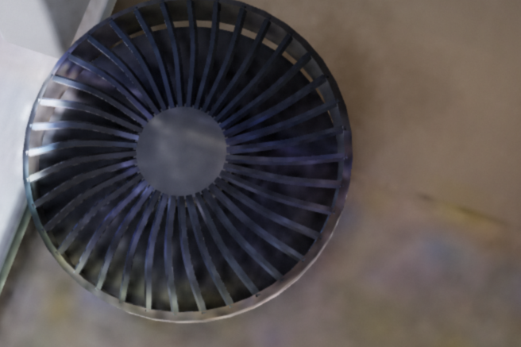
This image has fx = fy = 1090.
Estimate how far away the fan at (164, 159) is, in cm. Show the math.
Physical span ≈ 20.8 cm
Edge pixels: (23, 159), (352, 159)
Span in pixels = 352 − 23 = 329 px
Depth = focal length × physical span ÷ span in pixels = 1090 × 20.8 ÷ 329 = 68.9 cm
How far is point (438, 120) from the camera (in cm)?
74.8
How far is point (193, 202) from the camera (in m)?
0.670
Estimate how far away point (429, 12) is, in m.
0.766
